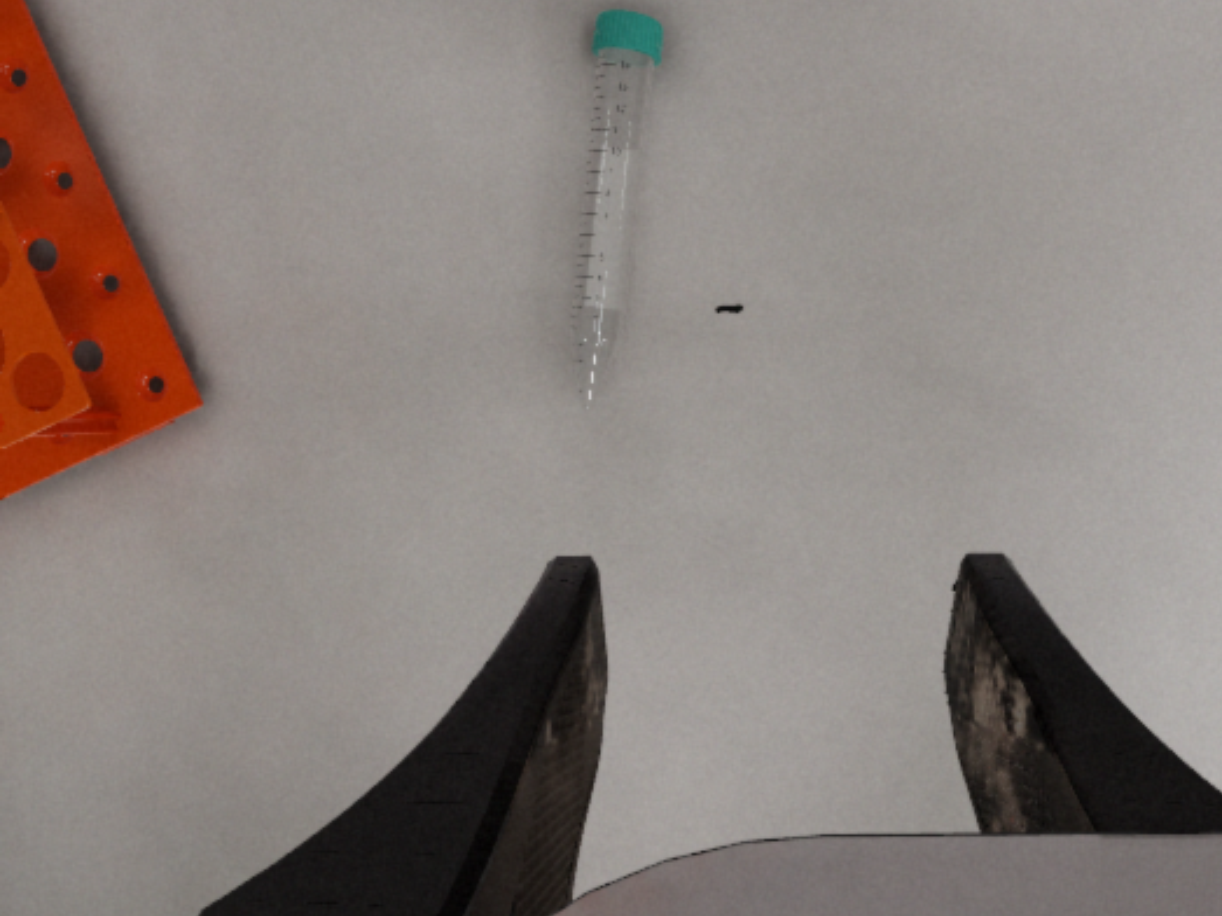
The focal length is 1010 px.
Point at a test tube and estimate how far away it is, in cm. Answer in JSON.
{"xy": [625, 82], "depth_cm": 30.1}
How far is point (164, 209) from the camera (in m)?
0.338
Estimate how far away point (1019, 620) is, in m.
0.124
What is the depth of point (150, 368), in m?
0.333
